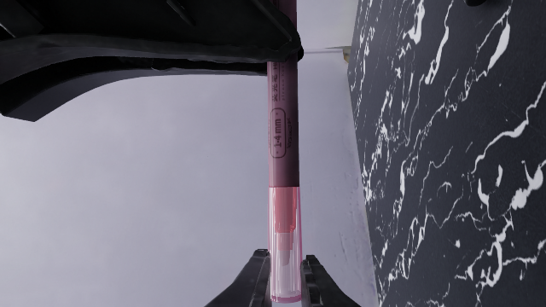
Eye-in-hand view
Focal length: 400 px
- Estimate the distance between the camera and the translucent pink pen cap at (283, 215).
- approximately 13.6 cm
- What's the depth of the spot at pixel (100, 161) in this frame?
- approximately 60.7 cm
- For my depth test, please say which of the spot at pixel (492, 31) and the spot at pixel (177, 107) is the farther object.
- the spot at pixel (177, 107)
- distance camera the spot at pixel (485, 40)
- approximately 21.3 cm
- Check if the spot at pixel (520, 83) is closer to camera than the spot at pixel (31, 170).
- yes
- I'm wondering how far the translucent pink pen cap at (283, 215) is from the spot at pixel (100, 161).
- approximately 54.1 cm
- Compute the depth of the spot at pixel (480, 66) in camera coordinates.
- approximately 21.8 cm
